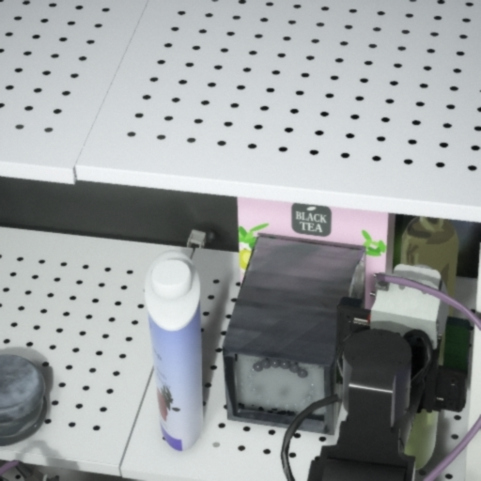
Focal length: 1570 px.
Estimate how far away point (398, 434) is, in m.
1.30
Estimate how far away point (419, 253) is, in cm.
161.9
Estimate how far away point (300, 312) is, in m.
1.58
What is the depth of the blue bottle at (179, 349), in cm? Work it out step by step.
True span ≈ 4.9 cm
Opposite edges: (152, 351), (201, 349)
Span in pixels = sqrt((201 - 152)^2 + (351 - 349)^2) = 49 px
Depth = focal length * true span / span in pixels = 1570 * 4.9 / 49 = 157.0 cm
